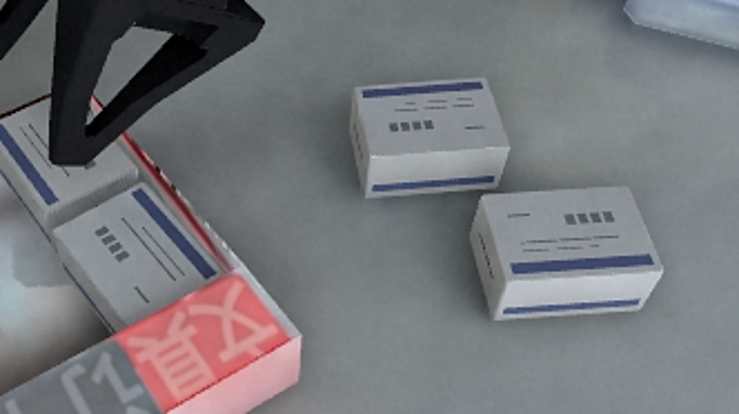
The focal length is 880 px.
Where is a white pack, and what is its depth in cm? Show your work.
Position in the image: (114, 274)
Opposite edges: (75, 286), (184, 227)
Apparent span = sqrt((184 - 75)^2 + (286 - 227)^2) = 124 px
Physical span ≈ 4.5 cm
Depth = focal length * physical span / apparent span = 880 * 4.5 / 124 = 31.9 cm
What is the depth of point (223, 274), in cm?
29.7
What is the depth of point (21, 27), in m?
0.330
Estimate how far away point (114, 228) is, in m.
0.310
